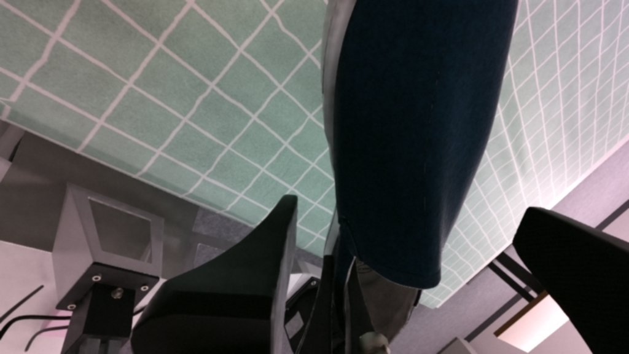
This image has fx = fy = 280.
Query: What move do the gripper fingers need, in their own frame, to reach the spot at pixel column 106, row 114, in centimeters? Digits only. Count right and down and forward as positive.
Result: -20.6, -1.7, 11.9
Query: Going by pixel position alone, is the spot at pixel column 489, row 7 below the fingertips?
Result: no
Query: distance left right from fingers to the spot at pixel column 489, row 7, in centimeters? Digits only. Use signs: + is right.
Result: 2.2
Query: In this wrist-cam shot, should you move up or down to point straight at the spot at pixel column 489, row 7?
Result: up
